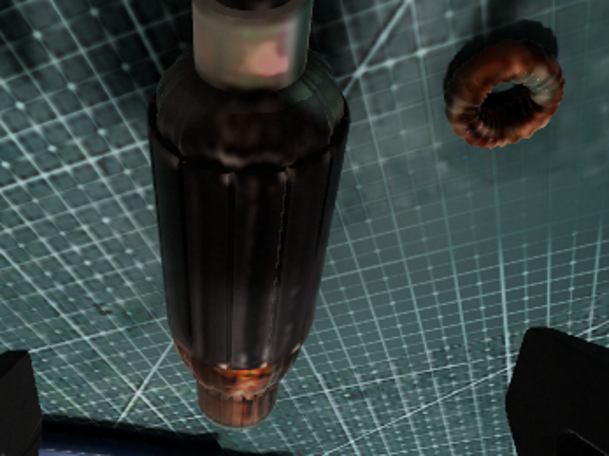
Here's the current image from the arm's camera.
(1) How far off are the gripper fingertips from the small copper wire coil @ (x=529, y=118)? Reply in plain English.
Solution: About 6.0 centimetres straight-line.
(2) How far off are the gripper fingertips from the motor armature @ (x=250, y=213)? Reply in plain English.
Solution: About 2.3 centimetres straight-line.
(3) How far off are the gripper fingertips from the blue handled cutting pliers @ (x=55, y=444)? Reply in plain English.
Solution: About 12.2 centimetres straight-line.
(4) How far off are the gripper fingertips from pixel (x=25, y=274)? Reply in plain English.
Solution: About 7.7 centimetres straight-line.
